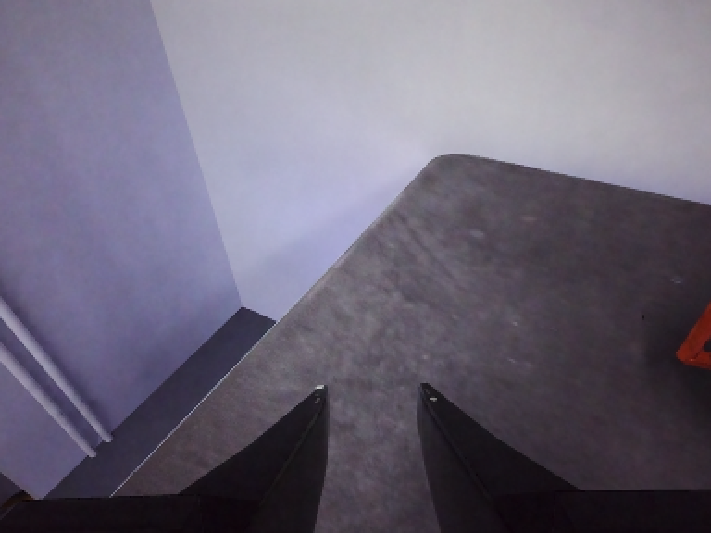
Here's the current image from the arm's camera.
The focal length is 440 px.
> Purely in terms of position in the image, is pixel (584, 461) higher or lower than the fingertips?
Lower.
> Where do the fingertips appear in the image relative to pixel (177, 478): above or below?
Above.
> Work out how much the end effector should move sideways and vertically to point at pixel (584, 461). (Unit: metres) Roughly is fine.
0.18 meters right, 0.18 meters down.
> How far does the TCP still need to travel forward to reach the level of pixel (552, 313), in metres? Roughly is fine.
0.34 meters.
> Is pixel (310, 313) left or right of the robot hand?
Left.
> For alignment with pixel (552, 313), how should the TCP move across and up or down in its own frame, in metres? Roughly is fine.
0.20 meters right, 0.10 meters down.
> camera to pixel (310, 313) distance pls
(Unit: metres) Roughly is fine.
0.49 meters.
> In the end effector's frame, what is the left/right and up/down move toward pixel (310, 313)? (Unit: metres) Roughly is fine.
0.06 meters left, 0.11 meters down.
